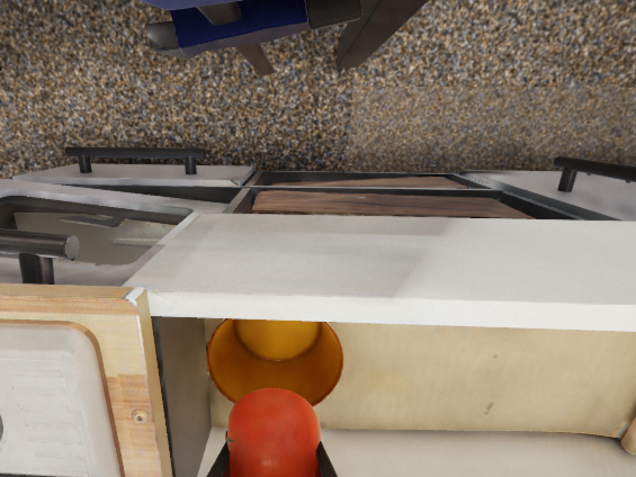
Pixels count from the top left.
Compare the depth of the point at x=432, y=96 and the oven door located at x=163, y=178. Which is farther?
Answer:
the point at x=432, y=96
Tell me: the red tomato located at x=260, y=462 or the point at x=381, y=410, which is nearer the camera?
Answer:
the red tomato located at x=260, y=462
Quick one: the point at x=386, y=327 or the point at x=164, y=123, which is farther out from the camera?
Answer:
the point at x=164, y=123
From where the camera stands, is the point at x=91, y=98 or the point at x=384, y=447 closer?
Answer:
the point at x=384, y=447
